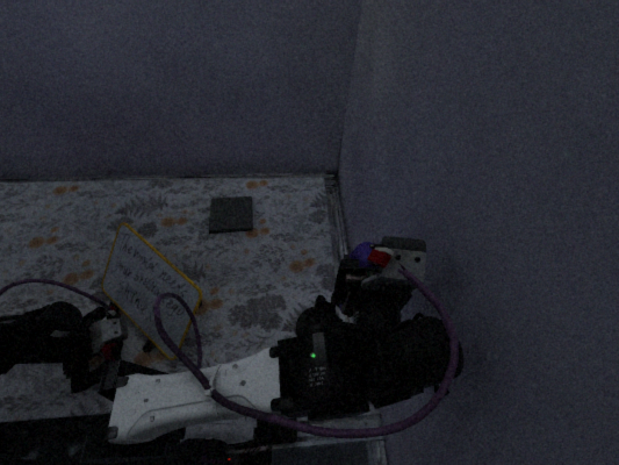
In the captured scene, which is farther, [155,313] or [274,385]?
[155,313]

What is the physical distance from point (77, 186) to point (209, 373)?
105.4cm

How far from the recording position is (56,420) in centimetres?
72.6

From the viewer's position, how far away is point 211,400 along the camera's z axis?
31.3 centimetres

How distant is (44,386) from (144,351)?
0.22 m

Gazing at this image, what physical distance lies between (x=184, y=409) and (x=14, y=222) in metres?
1.05

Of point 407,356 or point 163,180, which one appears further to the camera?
point 163,180

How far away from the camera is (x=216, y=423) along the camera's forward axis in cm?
49.1

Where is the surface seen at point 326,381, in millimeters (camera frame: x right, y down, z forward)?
(17, 137, 298)

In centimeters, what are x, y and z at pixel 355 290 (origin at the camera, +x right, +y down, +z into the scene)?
(5.5, 6.7, 37.6)

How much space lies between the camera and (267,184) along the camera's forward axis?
1133 millimetres

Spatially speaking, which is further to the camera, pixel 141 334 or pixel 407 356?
pixel 141 334

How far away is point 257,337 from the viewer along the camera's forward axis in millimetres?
832

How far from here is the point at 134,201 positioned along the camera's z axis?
1072mm

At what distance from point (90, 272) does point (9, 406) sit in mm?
330

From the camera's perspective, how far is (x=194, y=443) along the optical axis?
70.3 centimetres

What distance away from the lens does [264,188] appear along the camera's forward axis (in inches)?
44.10
